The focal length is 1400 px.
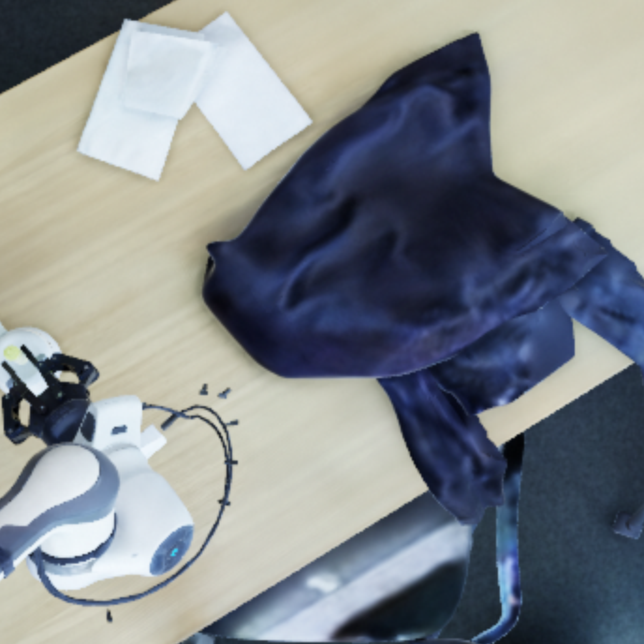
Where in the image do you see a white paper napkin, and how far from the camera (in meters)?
[234, 105], 1.933 meters

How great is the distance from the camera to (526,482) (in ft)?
8.821

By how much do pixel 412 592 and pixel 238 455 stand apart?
17.11 inches

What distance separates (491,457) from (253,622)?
47.9 cm

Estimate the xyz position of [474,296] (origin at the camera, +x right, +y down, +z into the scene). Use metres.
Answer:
(0.205, -0.034, 1.882)

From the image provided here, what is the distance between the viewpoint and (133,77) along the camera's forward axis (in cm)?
190.3

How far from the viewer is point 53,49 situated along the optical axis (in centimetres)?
265.5

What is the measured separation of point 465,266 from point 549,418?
890 mm

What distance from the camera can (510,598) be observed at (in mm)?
2031

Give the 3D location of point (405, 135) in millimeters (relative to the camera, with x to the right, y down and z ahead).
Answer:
(114, -256, 1918)

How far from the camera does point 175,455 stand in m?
1.888

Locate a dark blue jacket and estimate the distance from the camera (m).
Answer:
(455, 259), 1.894 m

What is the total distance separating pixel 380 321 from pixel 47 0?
1.182 metres

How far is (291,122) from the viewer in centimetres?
193.8

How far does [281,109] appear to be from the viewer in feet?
6.355

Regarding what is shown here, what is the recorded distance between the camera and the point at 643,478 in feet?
8.909
